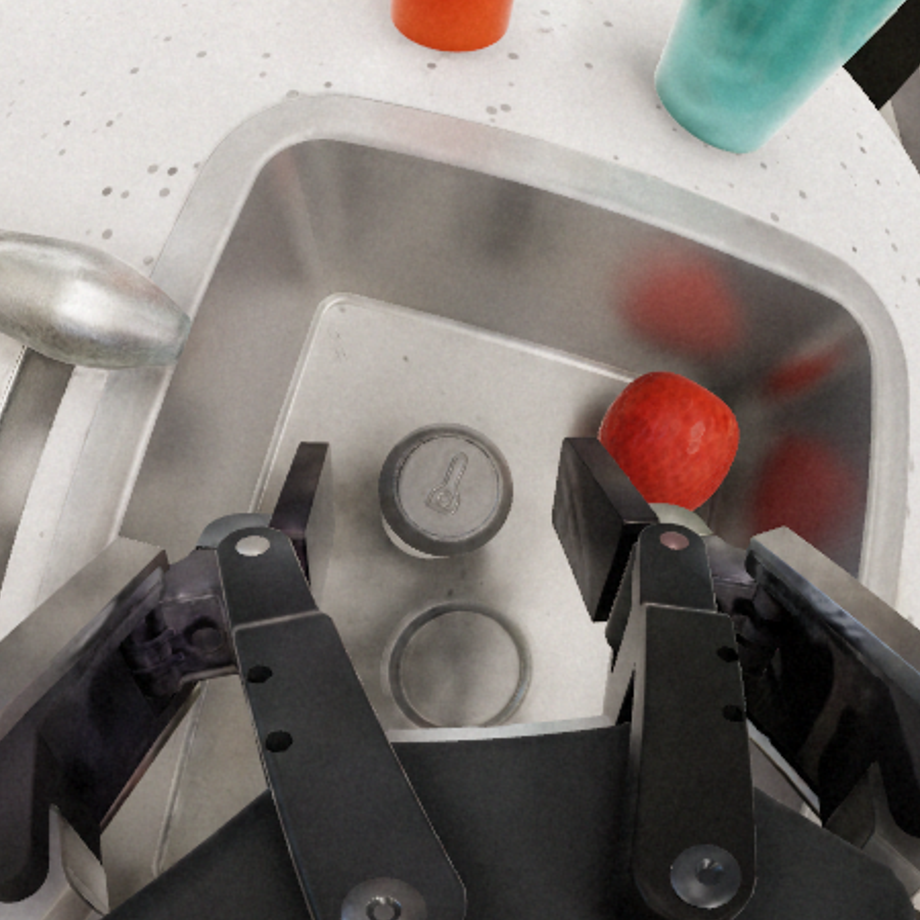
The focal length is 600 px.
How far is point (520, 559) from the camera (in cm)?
16.9
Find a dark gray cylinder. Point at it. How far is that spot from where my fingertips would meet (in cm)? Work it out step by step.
Where the fingertips would meet: at (444, 482), depth ≈ 13.2 cm
Dark gray cylinder: at (452, 491), depth ≈ 12.0 cm
Ahead = object depth - fingertip depth = 12.0 - 13.2 = -1.2 cm
Right of the fingertips ≈ 0.1 cm
Down from the fingertips ≈ 0.0 cm
Distance = √(ahead² + right² + down²) = √((-1.2)² + 0.1² + 0.0²) = 1.2 cm
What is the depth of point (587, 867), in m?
0.041
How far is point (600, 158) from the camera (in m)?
0.130
